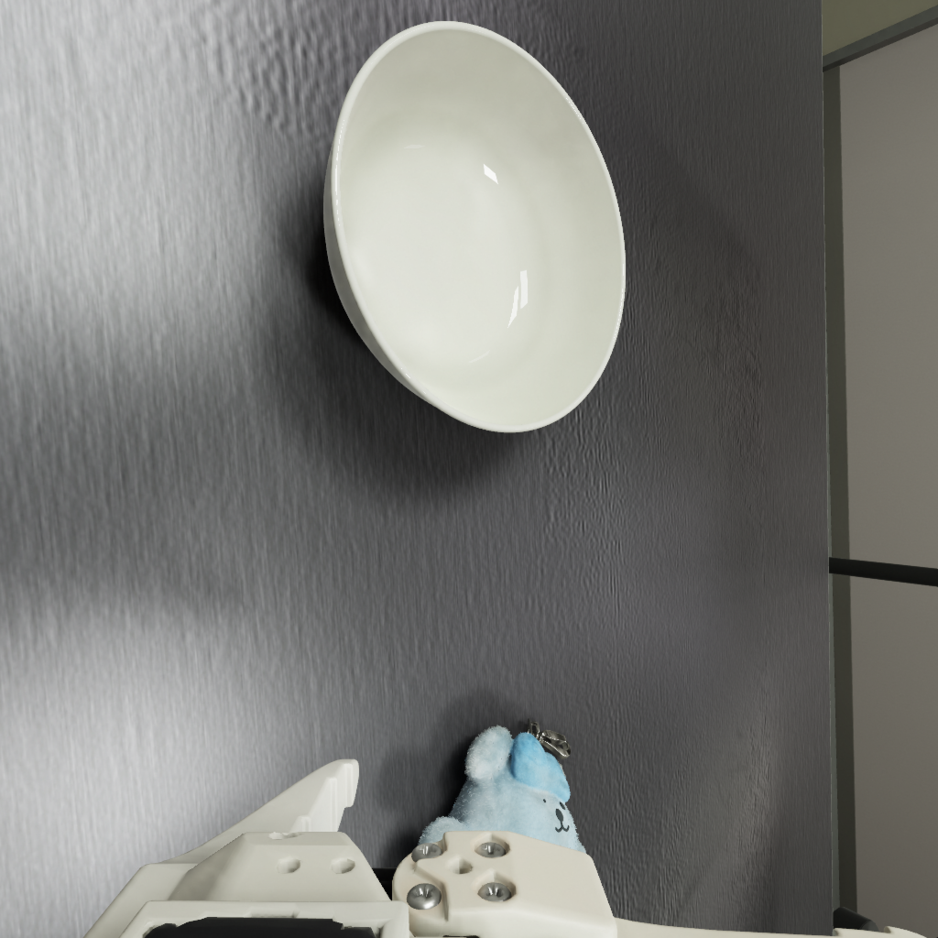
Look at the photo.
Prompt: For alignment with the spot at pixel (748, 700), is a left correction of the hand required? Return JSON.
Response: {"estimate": false}

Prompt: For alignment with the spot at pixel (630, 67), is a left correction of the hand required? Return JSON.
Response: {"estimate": false}

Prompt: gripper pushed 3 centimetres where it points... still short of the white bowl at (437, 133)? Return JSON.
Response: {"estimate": true}

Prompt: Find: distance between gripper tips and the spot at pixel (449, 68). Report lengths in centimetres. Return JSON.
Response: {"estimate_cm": 22.8}

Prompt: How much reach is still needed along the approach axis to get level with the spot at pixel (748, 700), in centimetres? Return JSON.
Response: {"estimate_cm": 27.8}

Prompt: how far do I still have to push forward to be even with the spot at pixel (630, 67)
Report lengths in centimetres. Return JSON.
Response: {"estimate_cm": 18.4}

